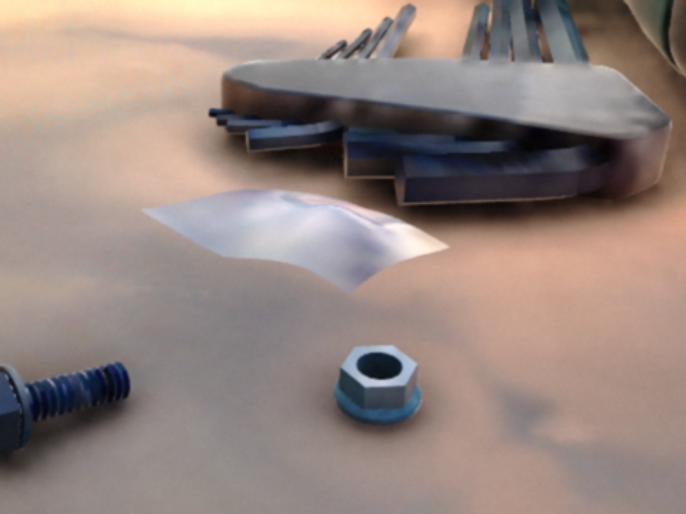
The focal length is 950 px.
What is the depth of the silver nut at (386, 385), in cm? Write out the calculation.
Actual span: about 1.2 cm
Opposite edges: (334, 385), (418, 385)
Span in pixels = 418 - 334 = 84 px
Distance from the camera = focal length * actual span / span in pixels = 950 * 1.2 / 84 = 13.6 cm
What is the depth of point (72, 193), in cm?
20.2
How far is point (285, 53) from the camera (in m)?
0.286
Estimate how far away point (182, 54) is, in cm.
28.4
